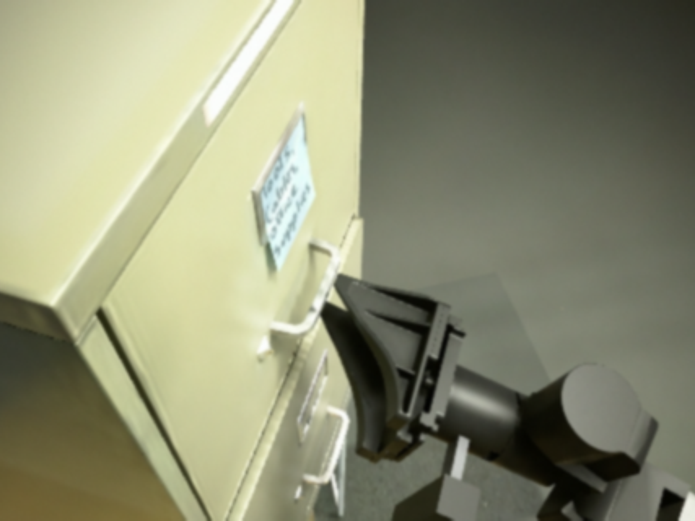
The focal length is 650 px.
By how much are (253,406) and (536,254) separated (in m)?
2.00

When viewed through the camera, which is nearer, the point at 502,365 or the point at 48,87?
the point at 48,87

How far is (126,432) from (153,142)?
13.6cm

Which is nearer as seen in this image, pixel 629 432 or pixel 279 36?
pixel 279 36

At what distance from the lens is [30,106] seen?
0.28m

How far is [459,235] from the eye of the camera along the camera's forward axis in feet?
7.89

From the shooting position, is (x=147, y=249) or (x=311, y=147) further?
(x=311, y=147)

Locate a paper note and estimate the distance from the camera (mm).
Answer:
(285,189), 433 mm

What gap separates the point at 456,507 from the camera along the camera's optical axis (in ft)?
1.32

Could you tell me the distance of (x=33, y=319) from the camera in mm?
233

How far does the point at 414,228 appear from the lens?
2424 millimetres

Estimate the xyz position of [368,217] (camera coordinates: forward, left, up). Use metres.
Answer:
(2.457, -0.079, 0.162)

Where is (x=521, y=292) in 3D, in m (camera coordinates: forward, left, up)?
(2.251, -0.596, -0.109)

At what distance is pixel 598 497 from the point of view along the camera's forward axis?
0.47 m

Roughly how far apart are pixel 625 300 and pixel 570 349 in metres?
0.30

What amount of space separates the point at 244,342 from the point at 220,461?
0.09 m

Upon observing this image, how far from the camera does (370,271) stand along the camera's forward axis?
2.30 m

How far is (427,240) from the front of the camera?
2.39m
